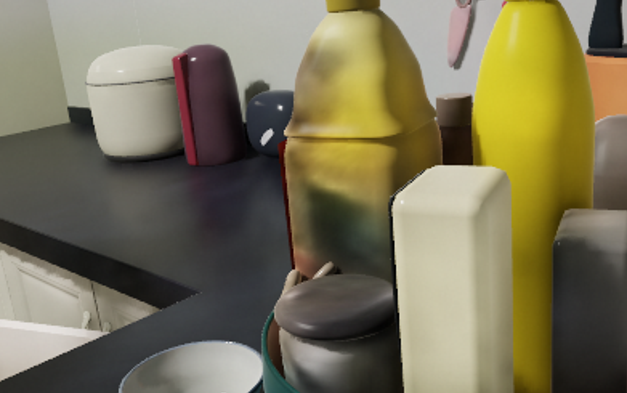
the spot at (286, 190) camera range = 49.0 cm.
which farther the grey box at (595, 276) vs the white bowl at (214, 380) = The white bowl.
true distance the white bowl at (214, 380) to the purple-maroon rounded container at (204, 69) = 87.4 cm.
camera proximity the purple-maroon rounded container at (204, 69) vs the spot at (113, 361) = The spot at (113, 361).
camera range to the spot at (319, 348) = 39.2 cm.
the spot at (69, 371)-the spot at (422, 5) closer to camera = The spot at (69, 371).
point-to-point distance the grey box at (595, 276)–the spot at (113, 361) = 44.4 cm.
